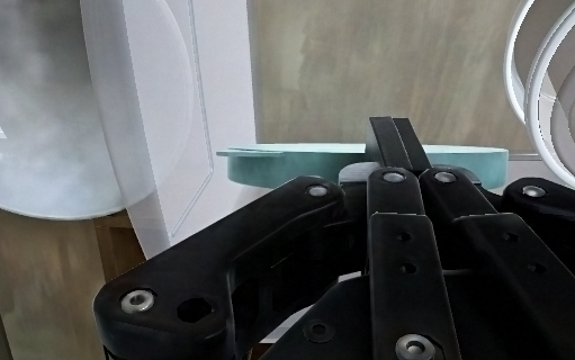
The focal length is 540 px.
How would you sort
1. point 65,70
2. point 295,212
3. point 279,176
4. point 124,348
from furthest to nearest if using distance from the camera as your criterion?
point 65,70
point 279,176
point 295,212
point 124,348

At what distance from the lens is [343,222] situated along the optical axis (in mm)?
118

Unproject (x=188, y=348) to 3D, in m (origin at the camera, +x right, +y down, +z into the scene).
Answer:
(-0.015, 0.025, 0.081)

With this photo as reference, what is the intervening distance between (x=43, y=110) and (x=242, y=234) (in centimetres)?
21.4

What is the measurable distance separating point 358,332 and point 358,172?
0.193 ft

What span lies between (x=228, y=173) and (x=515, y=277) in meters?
0.143

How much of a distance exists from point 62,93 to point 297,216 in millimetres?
207

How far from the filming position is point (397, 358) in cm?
7.1

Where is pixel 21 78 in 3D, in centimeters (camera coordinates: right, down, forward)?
(-13.2, -5.1, 27.0)

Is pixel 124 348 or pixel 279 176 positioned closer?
pixel 124 348

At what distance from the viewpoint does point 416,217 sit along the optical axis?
10.1cm

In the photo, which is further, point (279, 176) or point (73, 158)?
point (73, 158)

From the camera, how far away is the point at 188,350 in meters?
0.081

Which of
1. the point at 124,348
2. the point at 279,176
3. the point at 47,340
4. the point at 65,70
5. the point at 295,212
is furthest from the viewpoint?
the point at 47,340

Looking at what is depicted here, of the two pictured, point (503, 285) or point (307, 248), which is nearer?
point (503, 285)

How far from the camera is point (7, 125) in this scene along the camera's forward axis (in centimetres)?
27.4

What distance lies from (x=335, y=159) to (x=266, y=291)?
0.074 m

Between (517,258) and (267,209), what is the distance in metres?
0.049

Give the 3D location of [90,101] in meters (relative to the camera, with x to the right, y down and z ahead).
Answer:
(-0.100, -0.040, 0.275)

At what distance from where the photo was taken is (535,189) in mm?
118

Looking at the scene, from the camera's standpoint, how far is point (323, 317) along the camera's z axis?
0.087m

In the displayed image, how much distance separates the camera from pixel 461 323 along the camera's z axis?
0.281 feet

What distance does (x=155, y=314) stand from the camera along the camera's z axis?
8.4 cm
